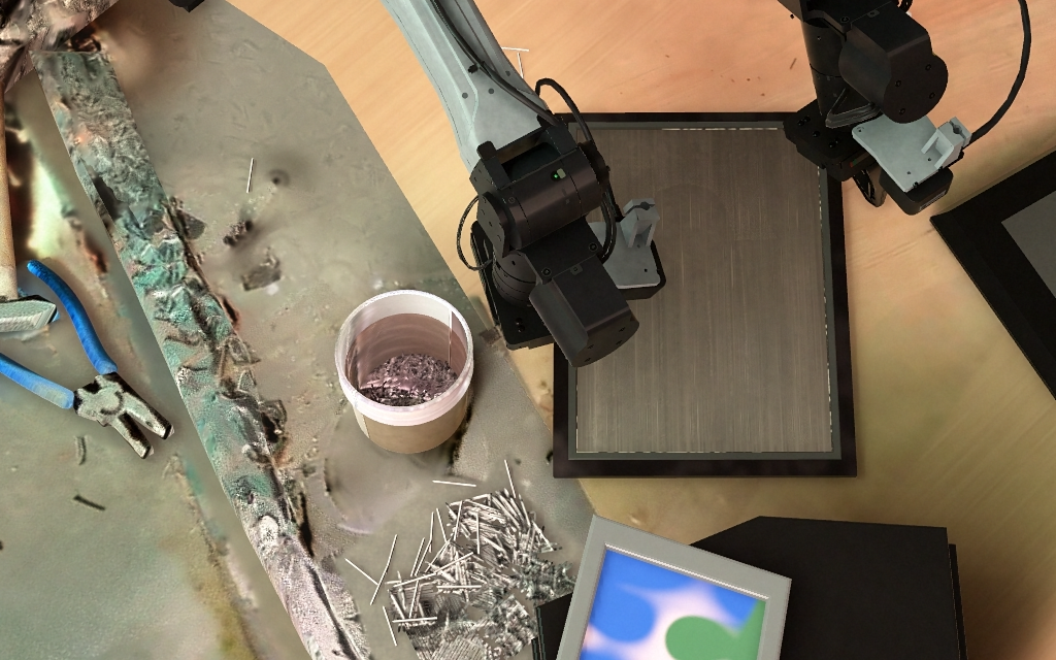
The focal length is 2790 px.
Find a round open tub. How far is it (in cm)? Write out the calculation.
Location: (440, 417)
Edge pixels: (404, 290), (404, 452)
Size in the image = 452 - 290 = 162 px
Actual size ~ 12.4 cm
Depth = focal length * actual size / size in the image = 2790 * 12.4 / 162 = 213.6 cm
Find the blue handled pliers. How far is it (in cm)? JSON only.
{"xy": [107, 397], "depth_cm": 214.8}
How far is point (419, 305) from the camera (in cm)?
208.3
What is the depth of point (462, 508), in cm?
208.2
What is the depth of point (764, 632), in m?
1.927
